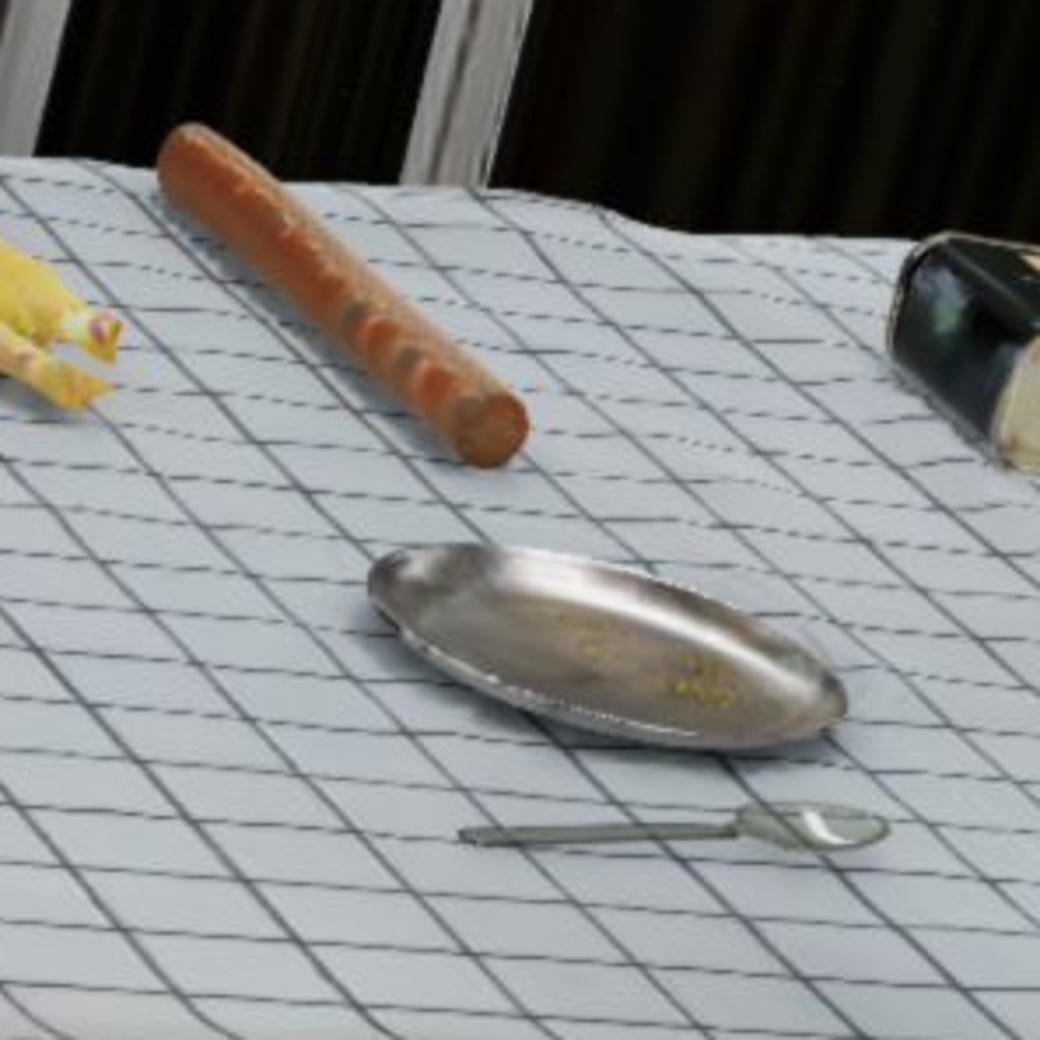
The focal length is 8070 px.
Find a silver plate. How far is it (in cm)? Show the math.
Pixel: (590, 639)
Edges: (368, 588), (847, 708)
Apparent size = sqrt((847 - 368)^2 + (708 - 588)^2) = 494 px
Real size ≈ 13.8 cm
Distance from the camera = focal length * real size / apparent size = 8070 * 13.8 / 494 = 225.4 cm
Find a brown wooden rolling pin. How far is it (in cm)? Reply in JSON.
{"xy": [306, 278], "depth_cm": 249.1}
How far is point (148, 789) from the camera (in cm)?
206.4
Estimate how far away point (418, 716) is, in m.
2.176
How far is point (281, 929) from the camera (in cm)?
199.2
